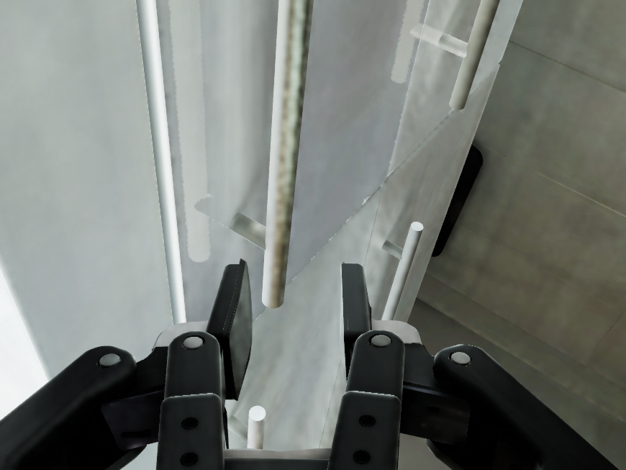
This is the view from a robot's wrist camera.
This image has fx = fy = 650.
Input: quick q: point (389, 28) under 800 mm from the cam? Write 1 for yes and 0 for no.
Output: 1
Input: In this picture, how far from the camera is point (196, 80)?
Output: 241 mm.
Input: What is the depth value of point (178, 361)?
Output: 146 mm.
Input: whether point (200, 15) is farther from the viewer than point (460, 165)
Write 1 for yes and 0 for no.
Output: 0
